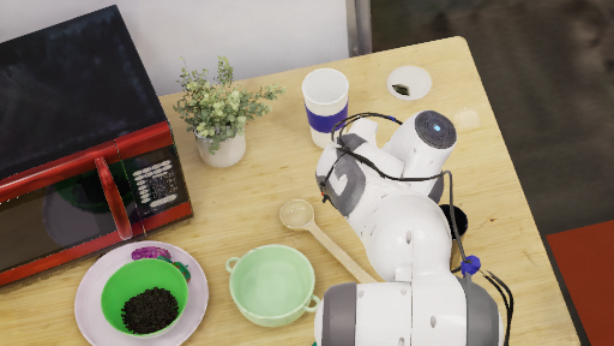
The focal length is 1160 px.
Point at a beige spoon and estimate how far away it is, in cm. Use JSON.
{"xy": [295, 220], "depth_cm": 221.8}
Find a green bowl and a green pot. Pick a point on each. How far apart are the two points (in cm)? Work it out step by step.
Green bowl: pixel (136, 270), depth ≈ 212.1 cm
Green pot: pixel (263, 287), depth ≈ 213.9 cm
Gap across the image ≈ 23.5 cm
Depth gap = 213.9 − 212.1 = 1.8 cm
Distance = √(gap across the image² + depth gap²) = √(23.5² + 1.8²) = 23.6 cm
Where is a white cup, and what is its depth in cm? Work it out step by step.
Position in the image: (327, 84)
Opposite edges: (306, 108), (347, 108)
Size in the image = 347 − 306 = 41 px
Physical size ≈ 7.9 cm
Depth = focal length × physical size / size in the image = 1160 × 7.9 / 41 = 223.5 cm
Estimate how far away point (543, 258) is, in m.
2.14
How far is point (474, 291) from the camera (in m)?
1.34
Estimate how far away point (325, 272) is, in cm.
215.2
